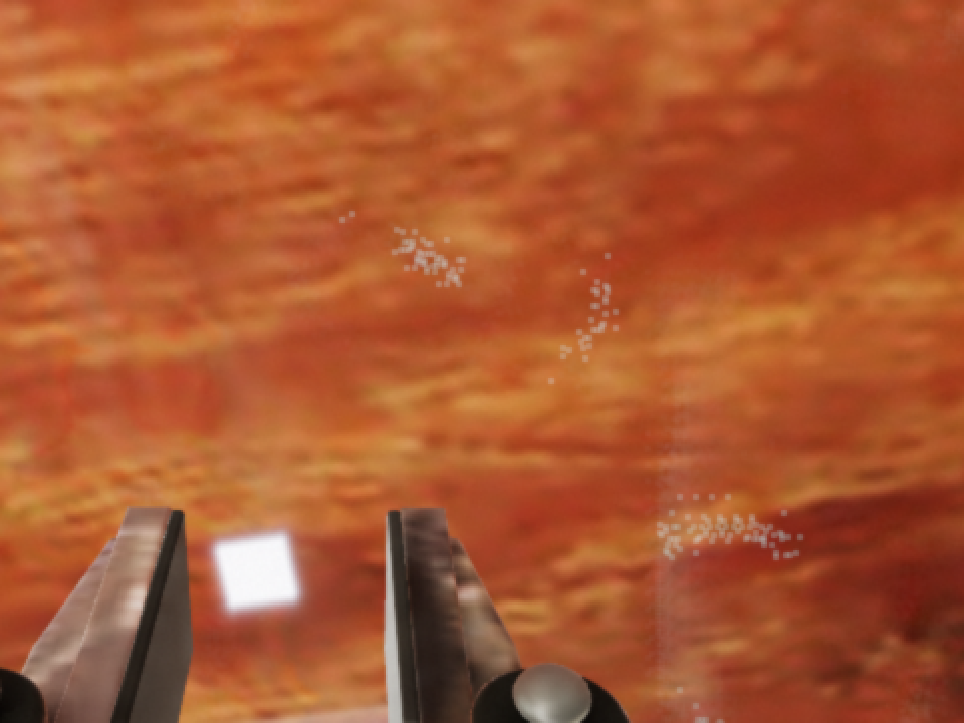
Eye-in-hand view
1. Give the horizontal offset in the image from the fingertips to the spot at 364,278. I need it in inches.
Right: 0.4 inches.
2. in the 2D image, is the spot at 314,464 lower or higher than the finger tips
Higher.
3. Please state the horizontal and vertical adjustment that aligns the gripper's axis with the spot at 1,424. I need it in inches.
Left: 2.5 inches, then down: 0.9 inches.
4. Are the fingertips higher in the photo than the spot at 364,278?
No.
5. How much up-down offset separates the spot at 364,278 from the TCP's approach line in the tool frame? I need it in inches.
Up: 0.3 inches.
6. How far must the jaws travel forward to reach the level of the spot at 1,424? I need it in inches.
3.6 inches.
